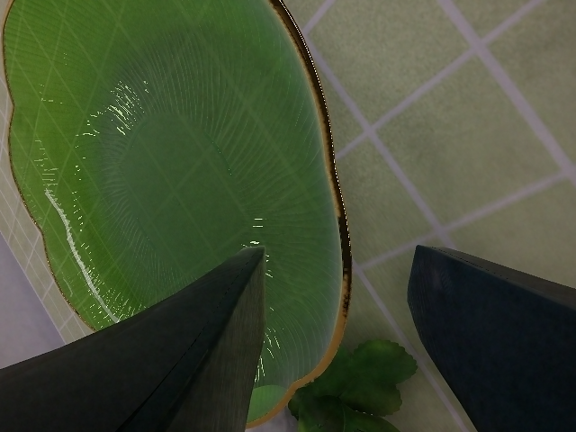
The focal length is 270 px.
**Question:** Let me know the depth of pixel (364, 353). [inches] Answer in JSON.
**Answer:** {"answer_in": 4.7}

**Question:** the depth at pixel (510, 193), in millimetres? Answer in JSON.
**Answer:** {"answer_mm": 90}

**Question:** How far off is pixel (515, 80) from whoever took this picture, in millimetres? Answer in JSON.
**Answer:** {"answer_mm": 82}

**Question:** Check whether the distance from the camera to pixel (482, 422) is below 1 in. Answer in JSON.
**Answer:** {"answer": false}

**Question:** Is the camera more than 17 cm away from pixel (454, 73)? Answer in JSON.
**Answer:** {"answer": false}

